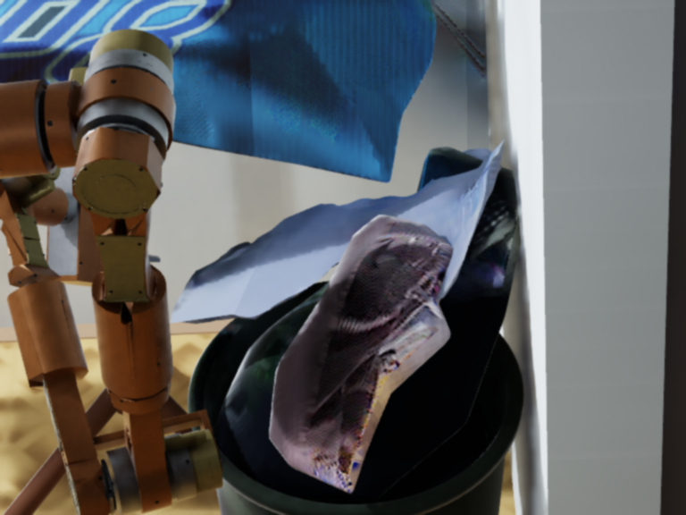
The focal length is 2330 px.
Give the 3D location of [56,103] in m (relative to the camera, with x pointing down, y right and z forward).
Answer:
(-0.131, -0.244, 1.980)

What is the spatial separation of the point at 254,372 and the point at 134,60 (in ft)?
2.586

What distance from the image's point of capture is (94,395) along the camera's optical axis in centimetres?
355.1

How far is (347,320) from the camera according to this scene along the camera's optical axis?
101.06 inches

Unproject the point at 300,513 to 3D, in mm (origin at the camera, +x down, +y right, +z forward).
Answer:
(286, -47, 2598)

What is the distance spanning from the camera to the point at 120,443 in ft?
7.426

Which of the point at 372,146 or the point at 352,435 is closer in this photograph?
the point at 352,435

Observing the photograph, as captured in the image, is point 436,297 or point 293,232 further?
point 293,232

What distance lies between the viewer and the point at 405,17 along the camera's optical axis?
2835mm

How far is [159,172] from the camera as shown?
6.417ft

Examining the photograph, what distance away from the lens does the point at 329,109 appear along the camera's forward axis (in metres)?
2.713

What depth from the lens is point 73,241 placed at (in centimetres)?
246.1

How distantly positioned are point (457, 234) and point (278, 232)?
27.0 cm

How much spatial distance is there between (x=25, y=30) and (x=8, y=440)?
3.056 ft

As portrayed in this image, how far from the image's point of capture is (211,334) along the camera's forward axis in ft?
11.954

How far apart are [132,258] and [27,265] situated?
0.317m

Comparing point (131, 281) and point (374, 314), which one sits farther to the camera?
point (374, 314)

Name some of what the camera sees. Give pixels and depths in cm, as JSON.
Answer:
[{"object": "light blue cloth", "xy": [313, 243], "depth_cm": 273.3}, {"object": "dusky pink garment", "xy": [346, 341], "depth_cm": 255.6}]
